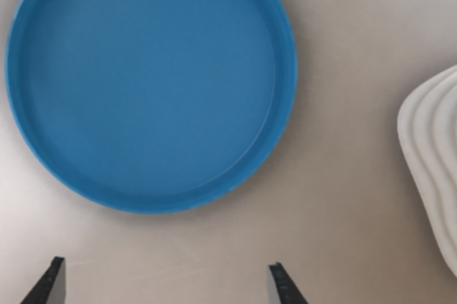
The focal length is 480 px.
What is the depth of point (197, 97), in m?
0.23
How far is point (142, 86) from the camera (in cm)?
23.3
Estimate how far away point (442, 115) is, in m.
0.20
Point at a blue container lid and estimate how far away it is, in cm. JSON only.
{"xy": [160, 45], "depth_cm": 23.3}
